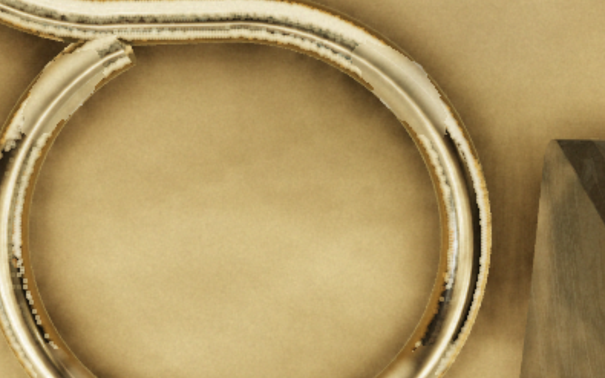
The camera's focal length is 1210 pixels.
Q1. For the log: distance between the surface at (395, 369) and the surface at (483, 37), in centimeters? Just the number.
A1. 2.4

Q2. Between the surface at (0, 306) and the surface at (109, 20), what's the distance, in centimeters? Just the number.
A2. 2.2

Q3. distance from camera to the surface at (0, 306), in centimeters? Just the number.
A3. 8.4

